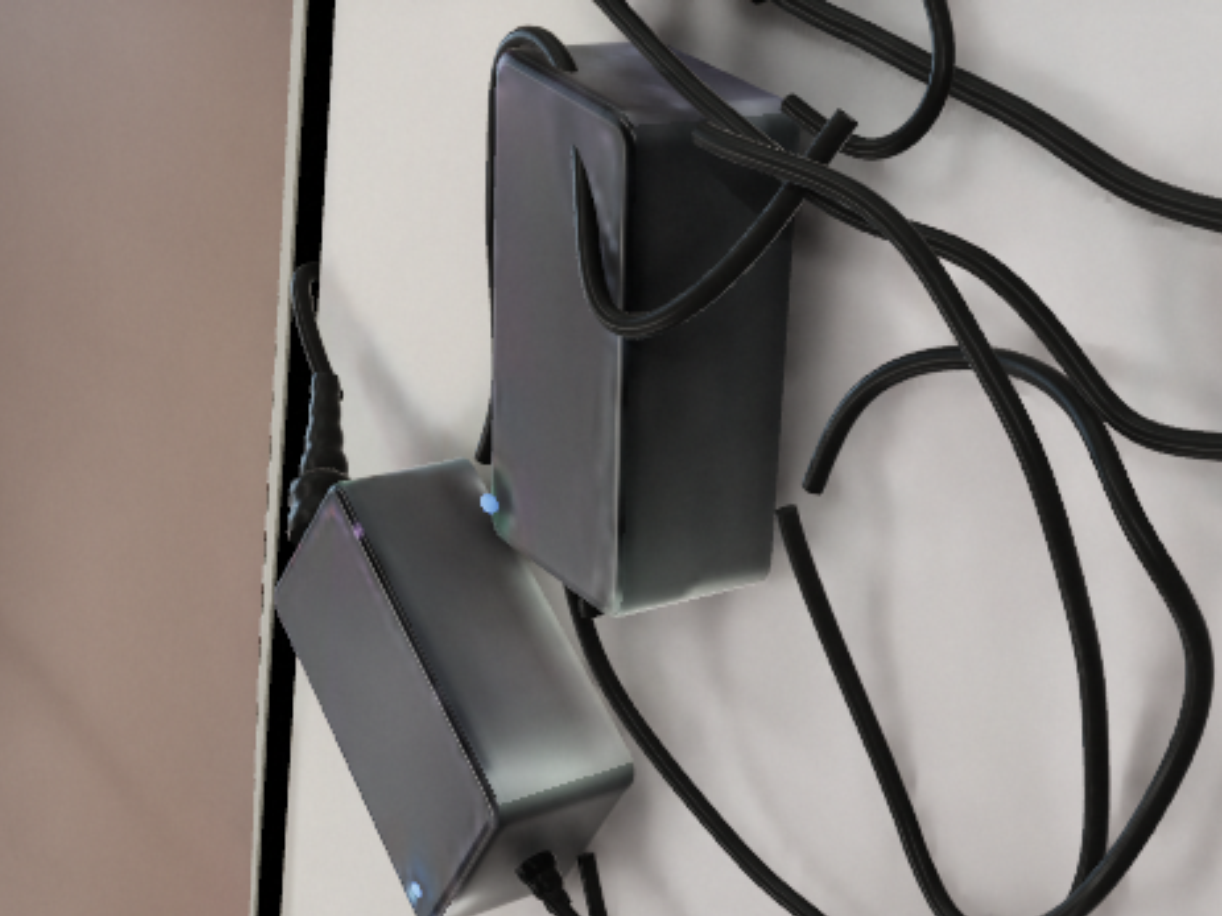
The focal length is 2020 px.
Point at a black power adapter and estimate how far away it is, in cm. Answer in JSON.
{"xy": [407, 619], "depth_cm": 38.8}
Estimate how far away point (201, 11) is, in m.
0.466
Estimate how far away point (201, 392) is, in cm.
50.3
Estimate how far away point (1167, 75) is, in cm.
26.6
